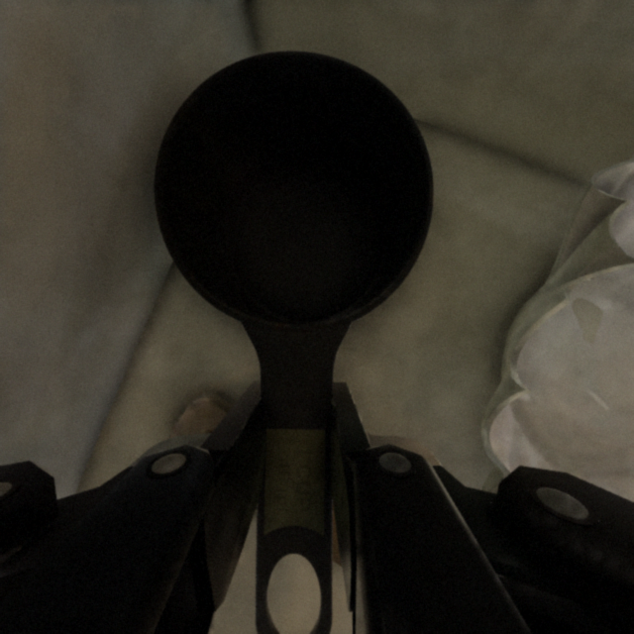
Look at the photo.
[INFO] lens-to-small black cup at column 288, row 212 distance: 10.9 cm
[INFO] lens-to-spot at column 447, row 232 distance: 11.5 cm
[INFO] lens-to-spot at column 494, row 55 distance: 8.4 cm
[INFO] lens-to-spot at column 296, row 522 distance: 6.2 cm
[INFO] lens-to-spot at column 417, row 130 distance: 7.1 cm
